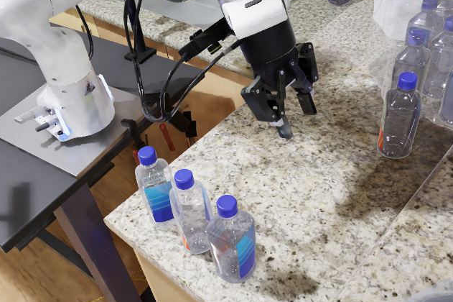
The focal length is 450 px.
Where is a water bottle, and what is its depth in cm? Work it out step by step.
Location: (233, 241)
Edge pixels: (209, 248), (255, 244)
Size in pixels = √((255 − 209)² + (248 − 244)²) = 46 px
Actual size ≈ 7.4 cm
Distance from the camera = focal length × actual size ÷ size in pixels = 450 × 7.4 ÷ 46 = 72.4 cm
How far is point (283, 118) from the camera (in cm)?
64.7
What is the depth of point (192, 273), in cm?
78.8
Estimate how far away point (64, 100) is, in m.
1.040
